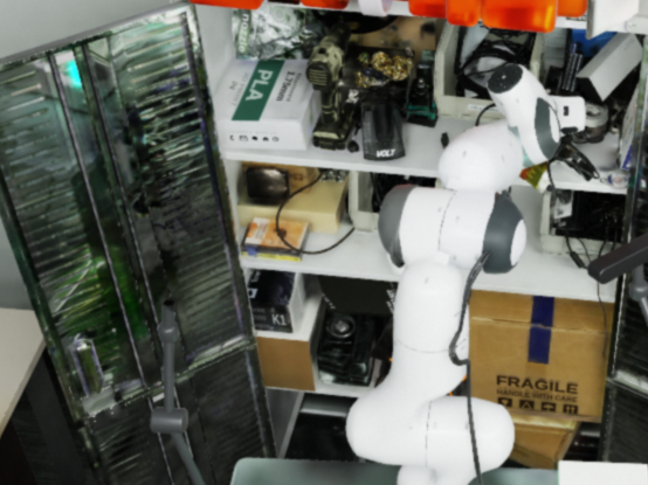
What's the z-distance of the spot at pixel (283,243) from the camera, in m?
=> 2.68 metres
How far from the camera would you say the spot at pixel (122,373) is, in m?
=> 2.69 metres
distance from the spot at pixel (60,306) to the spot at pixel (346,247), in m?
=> 0.62 metres
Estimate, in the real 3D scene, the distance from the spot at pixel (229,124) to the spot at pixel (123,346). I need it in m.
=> 0.56 metres
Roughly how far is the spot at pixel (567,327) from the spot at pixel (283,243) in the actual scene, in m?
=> 0.66 metres
